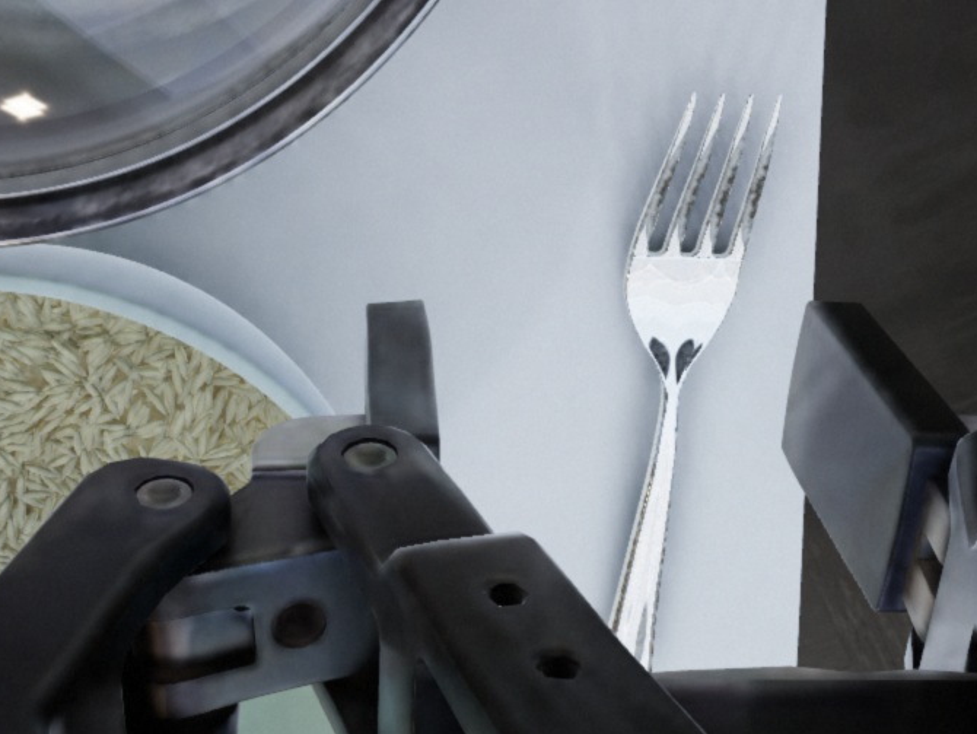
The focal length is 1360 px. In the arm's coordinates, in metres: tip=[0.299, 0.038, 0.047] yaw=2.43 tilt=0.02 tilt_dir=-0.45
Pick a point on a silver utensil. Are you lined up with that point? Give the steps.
Silver utensil: at (690, 298)
Going straight down, the gripper lands at: (513, 99)
Offset right in the image ≈ 0.042 m
Offset up in the image ≈ -0.043 m
Image right, in the arm's axes = (cos(yaw), sin(yaw)) = (cos(2.43), sin(2.43)) = (-0.757, 0.653)
Image up, in the arm's axes = (-sin(yaw), cos(yaw)) = (-0.653, -0.757)
Move = offset right × image right + offset up × image up = 0.042 × (-0.757, 0.653) + (-0.043) × (-0.653, -0.757) = (-0.004, 0.060) m
New position = tip + move = (0.299, 0.038) + (-0.004, 0.060) = (0.295, 0.098) m
Length of the move = √((-0.004)² + 0.060²) = 0.060 m
Lined up (within 0.02 m)? 0.060 ≥ 0.02, so no
